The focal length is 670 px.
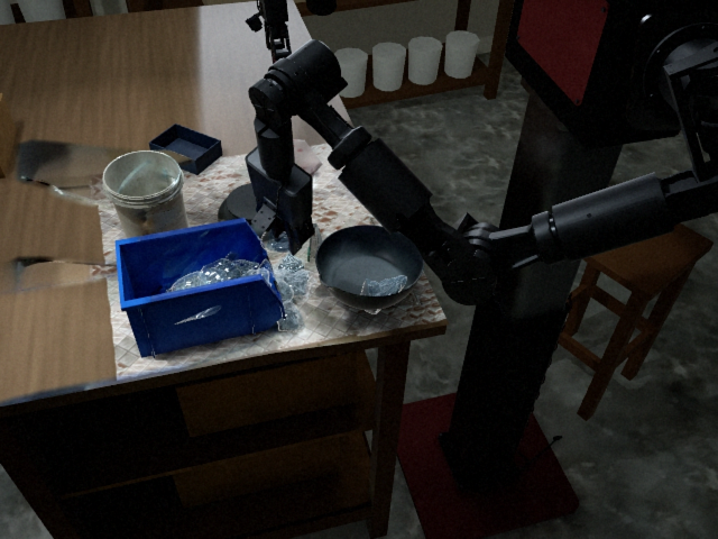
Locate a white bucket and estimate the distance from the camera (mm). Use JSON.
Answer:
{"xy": [143, 191], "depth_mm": 1283}

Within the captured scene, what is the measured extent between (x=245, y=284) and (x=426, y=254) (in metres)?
0.357

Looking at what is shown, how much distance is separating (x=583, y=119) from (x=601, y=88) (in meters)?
0.068

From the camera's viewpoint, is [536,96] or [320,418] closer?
[536,96]

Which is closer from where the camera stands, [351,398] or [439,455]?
[351,398]

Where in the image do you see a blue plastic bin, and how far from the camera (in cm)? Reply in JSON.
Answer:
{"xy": [251, 302], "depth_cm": 110.8}

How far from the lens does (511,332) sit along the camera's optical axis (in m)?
1.505

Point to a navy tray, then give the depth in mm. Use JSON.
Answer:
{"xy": [177, 146], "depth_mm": 1538}

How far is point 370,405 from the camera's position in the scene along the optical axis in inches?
61.31

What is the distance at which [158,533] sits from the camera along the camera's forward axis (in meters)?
1.709

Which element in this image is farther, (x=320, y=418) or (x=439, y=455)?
(x=439, y=455)

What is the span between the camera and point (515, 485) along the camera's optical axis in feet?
6.582

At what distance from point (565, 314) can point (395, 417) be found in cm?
44.6

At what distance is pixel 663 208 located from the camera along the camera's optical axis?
0.756m

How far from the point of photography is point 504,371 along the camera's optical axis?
1.611 metres

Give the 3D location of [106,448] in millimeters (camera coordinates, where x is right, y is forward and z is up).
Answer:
(-550, 1465, -389)

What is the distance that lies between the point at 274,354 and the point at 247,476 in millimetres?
716

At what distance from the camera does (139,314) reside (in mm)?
1050

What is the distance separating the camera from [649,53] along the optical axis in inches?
35.11

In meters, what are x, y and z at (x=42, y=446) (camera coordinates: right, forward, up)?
(-0.672, 1.429, -0.375)
